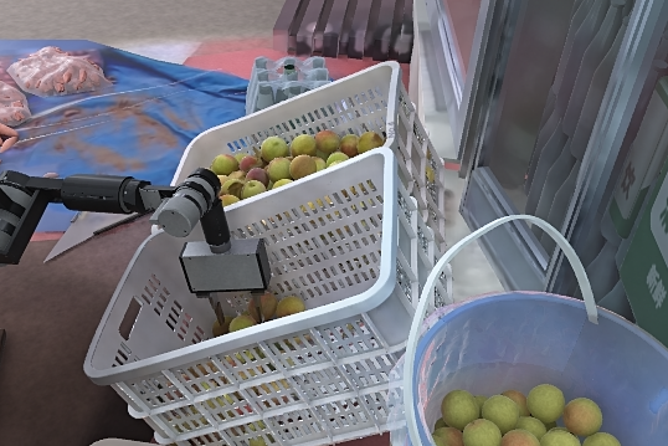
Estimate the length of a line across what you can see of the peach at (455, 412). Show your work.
Actual size: about 4.7 cm
Edge pixels: (445, 423), (472, 396)
Apparent size = sqrt((472 - 445)^2 + (423 - 396)^2) = 38 px
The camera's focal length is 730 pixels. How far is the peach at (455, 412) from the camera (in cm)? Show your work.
Distance = focal length * actual size / apparent size = 730 * 4.7 / 38 = 90.3 cm
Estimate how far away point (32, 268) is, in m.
1.613
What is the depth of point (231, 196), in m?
1.445
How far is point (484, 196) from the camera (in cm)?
145.3
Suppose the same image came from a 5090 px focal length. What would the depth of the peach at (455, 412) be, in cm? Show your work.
Distance = focal length * actual size / apparent size = 5090 * 4.7 / 38 = 629.6 cm
